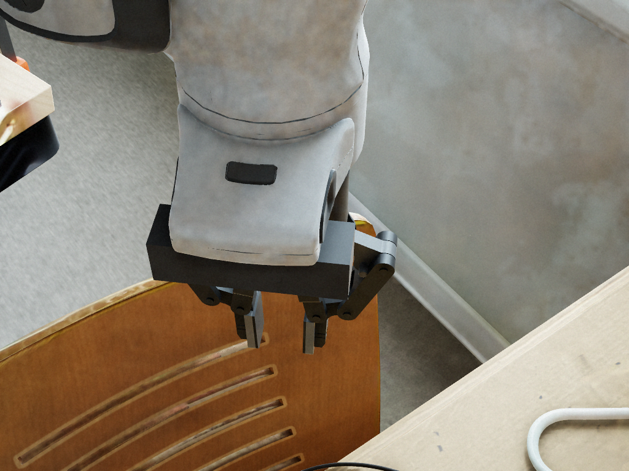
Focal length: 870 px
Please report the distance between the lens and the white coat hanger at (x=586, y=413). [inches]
23.7 in
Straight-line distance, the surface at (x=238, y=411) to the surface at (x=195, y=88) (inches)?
16.3 in
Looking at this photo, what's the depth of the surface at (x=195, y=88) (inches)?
14.6 in
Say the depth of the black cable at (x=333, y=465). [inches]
23.0 in
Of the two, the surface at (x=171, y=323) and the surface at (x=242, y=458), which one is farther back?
the surface at (x=242, y=458)
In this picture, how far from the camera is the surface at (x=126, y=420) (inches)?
26.7 in
